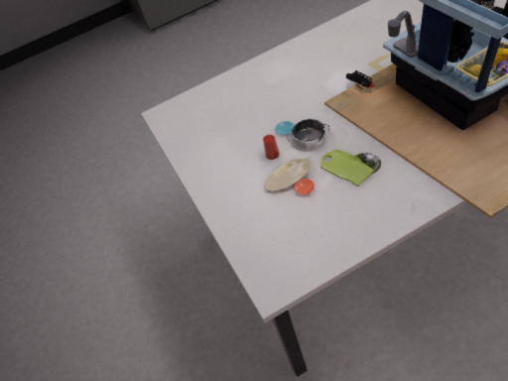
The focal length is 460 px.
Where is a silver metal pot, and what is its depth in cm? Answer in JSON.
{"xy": [309, 136], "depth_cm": 137.6}
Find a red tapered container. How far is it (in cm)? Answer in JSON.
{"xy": [270, 141], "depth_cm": 130.4}
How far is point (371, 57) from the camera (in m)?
1.55
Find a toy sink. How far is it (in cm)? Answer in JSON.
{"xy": [438, 90], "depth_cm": 127.9}
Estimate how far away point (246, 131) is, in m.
1.44
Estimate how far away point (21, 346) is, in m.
1.97
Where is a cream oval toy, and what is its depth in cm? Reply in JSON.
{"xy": [293, 168], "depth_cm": 129.6}
